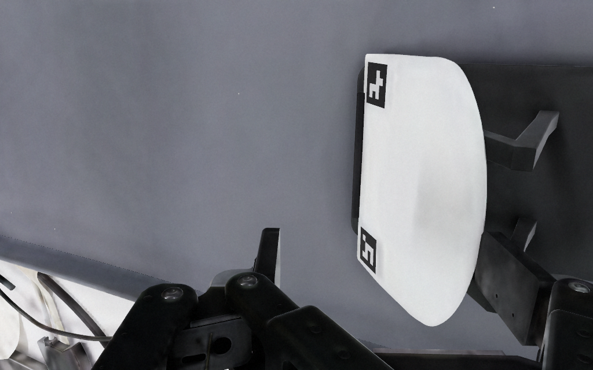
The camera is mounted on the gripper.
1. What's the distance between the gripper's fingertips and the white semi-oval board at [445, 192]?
3.5 cm.
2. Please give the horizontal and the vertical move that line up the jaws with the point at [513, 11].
6.9 cm to the right and 8.7 cm up.
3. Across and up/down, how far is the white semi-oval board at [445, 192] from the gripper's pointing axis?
2.8 cm to the right and 1.7 cm up.
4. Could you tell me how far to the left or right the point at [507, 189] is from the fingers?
7.5 cm to the right.
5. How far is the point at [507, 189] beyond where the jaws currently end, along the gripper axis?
5.4 cm.
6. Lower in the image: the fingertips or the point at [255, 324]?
The point at [255, 324].
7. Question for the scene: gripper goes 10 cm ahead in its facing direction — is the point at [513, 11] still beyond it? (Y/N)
N.
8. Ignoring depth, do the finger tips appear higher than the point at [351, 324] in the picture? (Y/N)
Y.
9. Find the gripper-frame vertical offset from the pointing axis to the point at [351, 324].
10.3 cm down.
